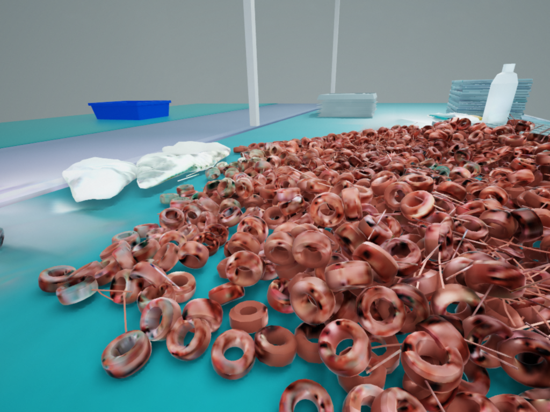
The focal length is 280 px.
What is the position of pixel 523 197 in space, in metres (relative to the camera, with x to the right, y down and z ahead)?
(0.259, -0.009, 0.293)

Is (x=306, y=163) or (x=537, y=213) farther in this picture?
(x=306, y=163)

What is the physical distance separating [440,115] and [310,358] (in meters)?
1.04

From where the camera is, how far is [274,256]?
0.21 meters

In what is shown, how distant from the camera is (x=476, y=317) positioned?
15.4cm

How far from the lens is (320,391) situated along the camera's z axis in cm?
13.9

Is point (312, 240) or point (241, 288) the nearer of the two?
point (312, 240)

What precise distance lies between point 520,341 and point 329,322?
3.72 inches

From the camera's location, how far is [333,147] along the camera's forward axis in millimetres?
588

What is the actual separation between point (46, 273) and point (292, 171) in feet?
0.99

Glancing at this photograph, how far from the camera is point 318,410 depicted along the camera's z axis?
137 millimetres

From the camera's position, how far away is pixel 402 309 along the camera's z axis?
152 mm

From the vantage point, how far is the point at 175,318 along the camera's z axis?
7.12 inches

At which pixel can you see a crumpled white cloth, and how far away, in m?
[193, 159], 0.526 m

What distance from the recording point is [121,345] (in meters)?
0.17

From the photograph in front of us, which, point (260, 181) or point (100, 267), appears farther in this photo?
point (260, 181)

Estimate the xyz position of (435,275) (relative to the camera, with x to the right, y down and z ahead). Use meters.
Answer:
(0.098, 0.043, 0.173)

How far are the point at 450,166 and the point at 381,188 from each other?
0.993 feet
